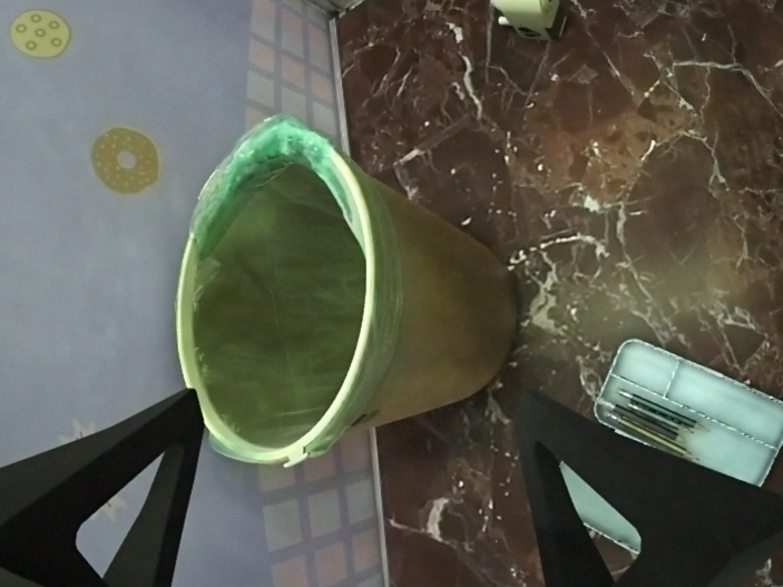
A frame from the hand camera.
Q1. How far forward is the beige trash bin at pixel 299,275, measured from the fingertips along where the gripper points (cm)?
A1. ~36.5 centimeters

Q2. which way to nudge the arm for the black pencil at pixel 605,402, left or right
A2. Right

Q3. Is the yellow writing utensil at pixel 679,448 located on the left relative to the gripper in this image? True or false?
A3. False

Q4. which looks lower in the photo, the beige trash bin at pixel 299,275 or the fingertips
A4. The fingertips

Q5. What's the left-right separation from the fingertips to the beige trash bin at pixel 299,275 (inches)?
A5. Left 2.8 inches

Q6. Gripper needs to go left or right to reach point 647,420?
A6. Right

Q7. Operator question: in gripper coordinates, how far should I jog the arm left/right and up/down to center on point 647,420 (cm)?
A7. Right 27.6 centimeters, then down 18.2 centimeters

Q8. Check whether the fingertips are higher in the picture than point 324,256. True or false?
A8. False

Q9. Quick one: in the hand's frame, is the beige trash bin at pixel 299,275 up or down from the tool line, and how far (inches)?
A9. Down 4.8 inches

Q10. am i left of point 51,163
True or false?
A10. False

